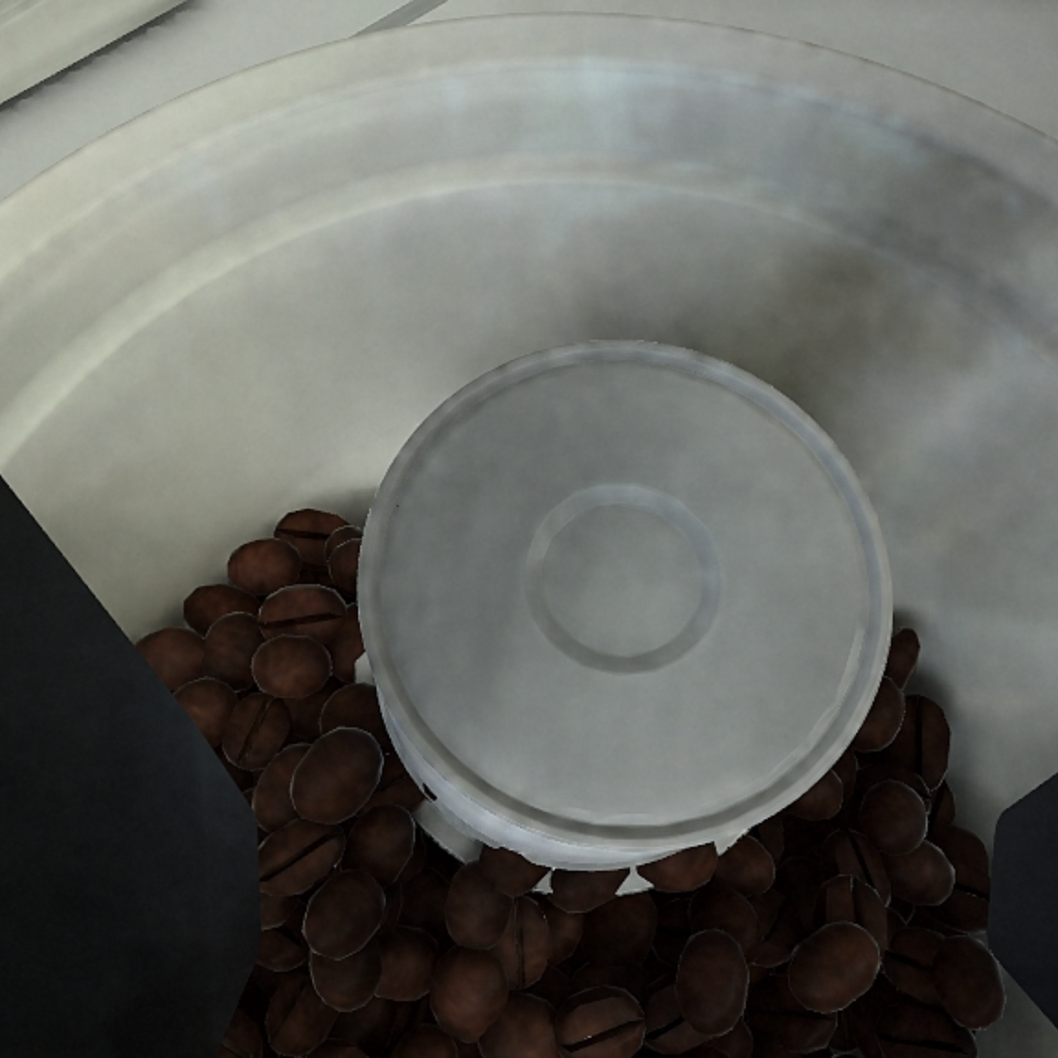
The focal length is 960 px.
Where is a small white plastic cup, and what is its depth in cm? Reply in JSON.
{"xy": [579, 559], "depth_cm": 6.8}
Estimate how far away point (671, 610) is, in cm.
6.7
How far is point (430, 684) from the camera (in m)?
0.065
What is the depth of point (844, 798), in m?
0.113
